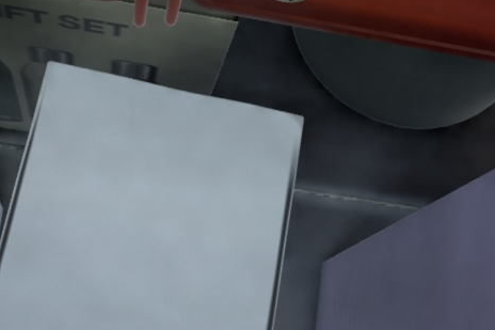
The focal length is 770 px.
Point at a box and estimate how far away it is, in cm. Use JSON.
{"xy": [200, 189], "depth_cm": 24.7}
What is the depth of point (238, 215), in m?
0.247
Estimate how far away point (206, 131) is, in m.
0.254
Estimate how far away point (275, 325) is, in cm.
49.1
